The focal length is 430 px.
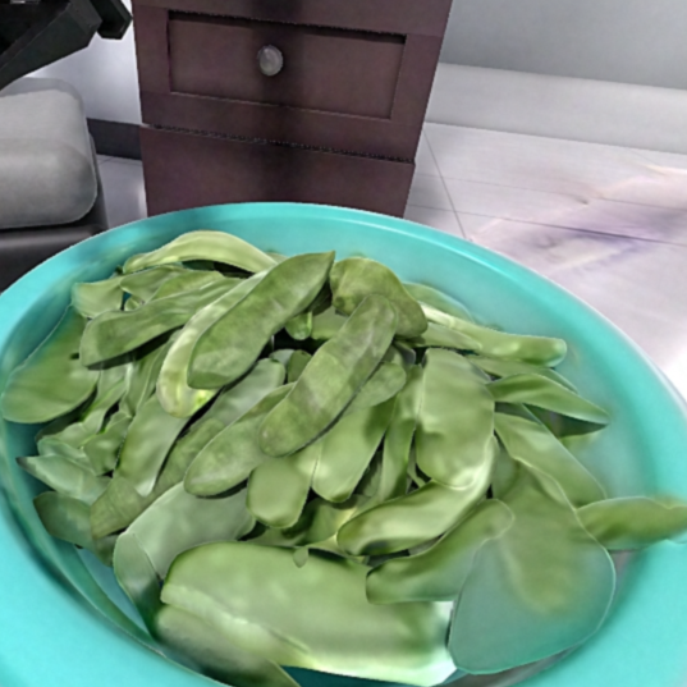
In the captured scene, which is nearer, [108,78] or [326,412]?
[326,412]

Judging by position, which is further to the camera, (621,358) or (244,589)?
(621,358)

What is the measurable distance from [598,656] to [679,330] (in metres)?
0.653

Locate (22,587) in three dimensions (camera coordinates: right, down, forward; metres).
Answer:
(-0.102, 0.076, 0.135)

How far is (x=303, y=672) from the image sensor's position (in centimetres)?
27.5

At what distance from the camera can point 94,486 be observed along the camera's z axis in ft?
0.672

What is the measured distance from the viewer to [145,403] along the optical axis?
21.8 centimetres

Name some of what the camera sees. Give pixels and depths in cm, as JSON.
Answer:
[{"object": "green pod", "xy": [335, 604], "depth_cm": 18.4}, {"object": "dark nightstand drawer", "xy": [319, 91], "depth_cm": 49.4}]

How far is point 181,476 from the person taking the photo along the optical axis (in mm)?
203

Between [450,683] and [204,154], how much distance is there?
1.872 feet

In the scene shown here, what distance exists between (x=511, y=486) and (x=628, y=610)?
0.065m

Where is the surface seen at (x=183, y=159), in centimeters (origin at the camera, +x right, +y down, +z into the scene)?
(-22.3, -25.6, 54.6)

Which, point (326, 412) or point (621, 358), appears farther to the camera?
point (621, 358)

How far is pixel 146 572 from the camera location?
0.182m

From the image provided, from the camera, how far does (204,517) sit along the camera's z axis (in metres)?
0.196

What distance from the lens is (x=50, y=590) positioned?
0.138 m

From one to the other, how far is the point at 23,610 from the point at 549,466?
23.6cm

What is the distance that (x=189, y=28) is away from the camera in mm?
455
